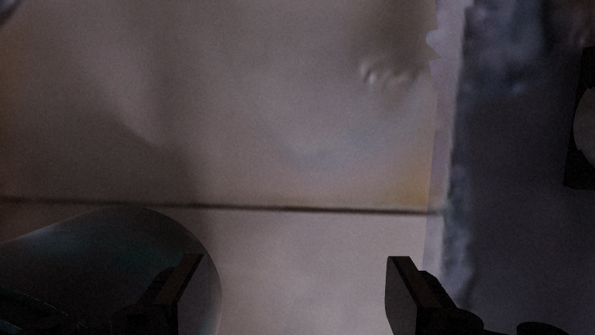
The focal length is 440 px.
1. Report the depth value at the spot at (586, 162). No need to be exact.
The spot at (586, 162) has a depth from the camera of 0.53 meters.
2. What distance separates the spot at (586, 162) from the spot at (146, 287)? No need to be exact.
The spot at (586, 162) and the spot at (146, 287) sit about 0.52 meters from each other.
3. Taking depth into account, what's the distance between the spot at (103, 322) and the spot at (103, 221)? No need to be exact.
The segment joining the spot at (103, 322) and the spot at (103, 221) has a length of 0.19 meters.
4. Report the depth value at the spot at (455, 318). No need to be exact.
The image puts the spot at (455, 318) at a depth of 0.11 meters.
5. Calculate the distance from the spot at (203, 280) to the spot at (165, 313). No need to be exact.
The spot at (165, 313) lies at a distance from the spot at (203, 280) of about 0.03 meters.
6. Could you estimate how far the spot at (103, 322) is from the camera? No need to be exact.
Along the camera's viewing axis, the spot at (103, 322) is 0.32 meters out.
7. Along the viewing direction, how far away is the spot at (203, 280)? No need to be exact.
The z-distance from the camera to the spot at (203, 280) is 0.15 meters.
